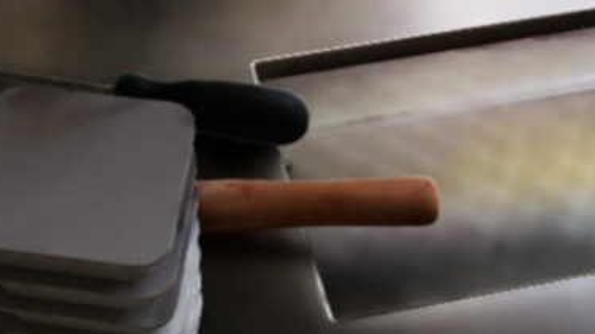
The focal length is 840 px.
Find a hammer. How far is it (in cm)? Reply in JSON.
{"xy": [272, 201], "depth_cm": 41.2}
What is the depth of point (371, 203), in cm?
40.8
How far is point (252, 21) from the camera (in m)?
0.523
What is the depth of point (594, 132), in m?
0.488
